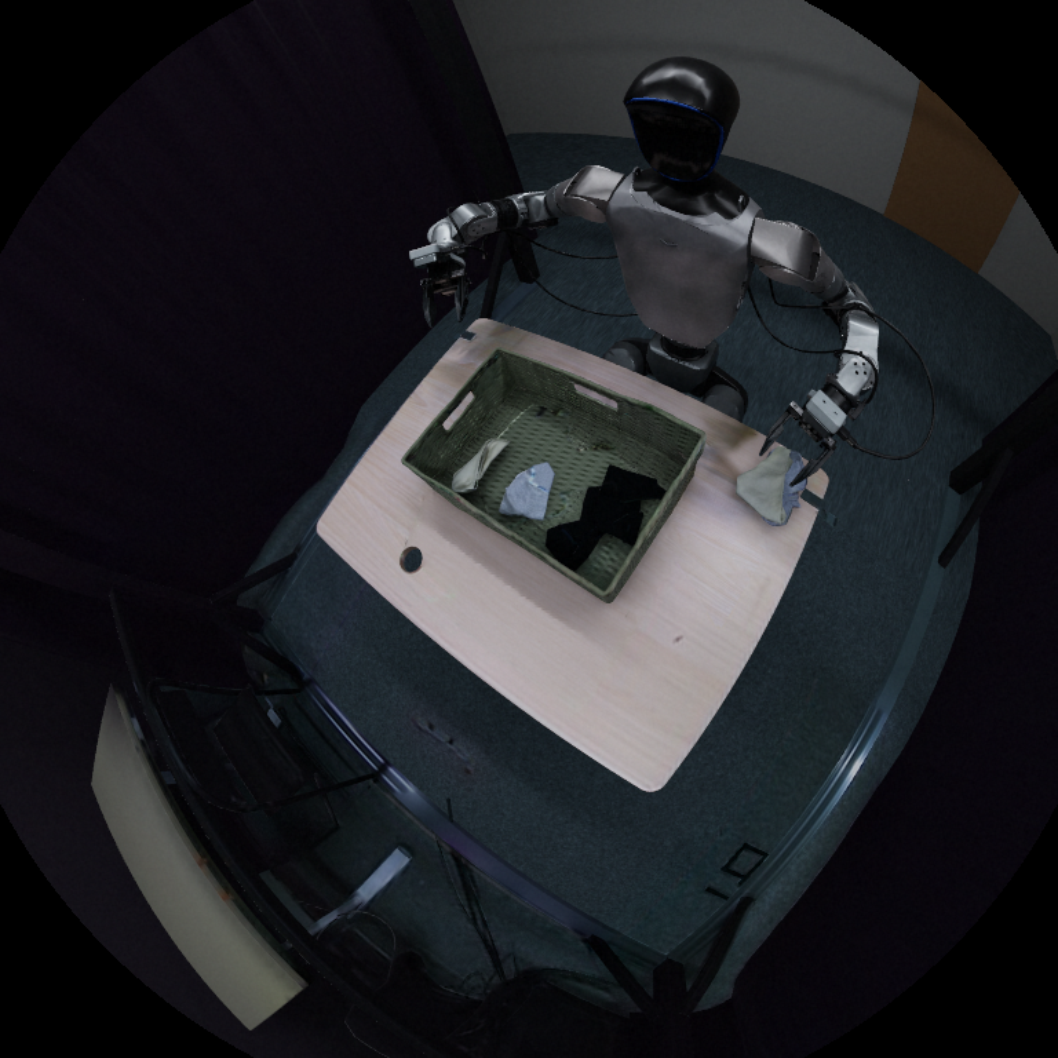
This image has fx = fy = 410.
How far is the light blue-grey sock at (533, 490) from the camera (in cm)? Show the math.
Actual span ≈ 6.8 cm
Edges: (510, 484), (549, 494)
Span in pixels = √((549 - 510)² + (494 - 484)²) = 40 px
Distance = focal length × actual span / span in pixels = 410 × 6.8 / 40 = 69.7 cm
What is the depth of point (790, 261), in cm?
35.2
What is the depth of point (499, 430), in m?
0.735
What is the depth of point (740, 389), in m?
0.716
